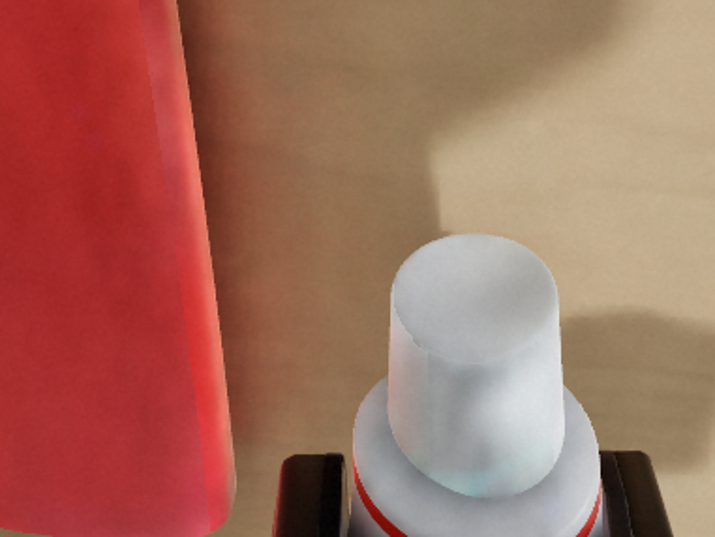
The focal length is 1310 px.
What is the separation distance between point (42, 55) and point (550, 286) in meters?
0.069

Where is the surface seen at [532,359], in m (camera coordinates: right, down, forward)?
(0.016, 0.008, 0.118)

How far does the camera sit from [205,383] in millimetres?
187

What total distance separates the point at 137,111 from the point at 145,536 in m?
0.073

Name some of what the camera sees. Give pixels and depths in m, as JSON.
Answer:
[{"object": "red case", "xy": [42, 209], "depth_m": 0.167}]

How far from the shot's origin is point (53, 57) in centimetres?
15.5

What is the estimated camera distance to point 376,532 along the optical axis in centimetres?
13.4

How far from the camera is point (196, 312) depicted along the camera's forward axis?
0.590ft

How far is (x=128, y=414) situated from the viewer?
186 mm

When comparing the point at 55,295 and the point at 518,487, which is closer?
the point at 518,487

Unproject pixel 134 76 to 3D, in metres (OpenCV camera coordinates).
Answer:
(-0.026, -0.023, 0.157)

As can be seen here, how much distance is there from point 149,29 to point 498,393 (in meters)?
0.066

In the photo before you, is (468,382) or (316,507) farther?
(316,507)

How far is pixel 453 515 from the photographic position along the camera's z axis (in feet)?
0.418

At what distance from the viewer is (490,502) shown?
0.419ft

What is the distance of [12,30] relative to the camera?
0.504 feet

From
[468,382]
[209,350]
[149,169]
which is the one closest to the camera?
[468,382]
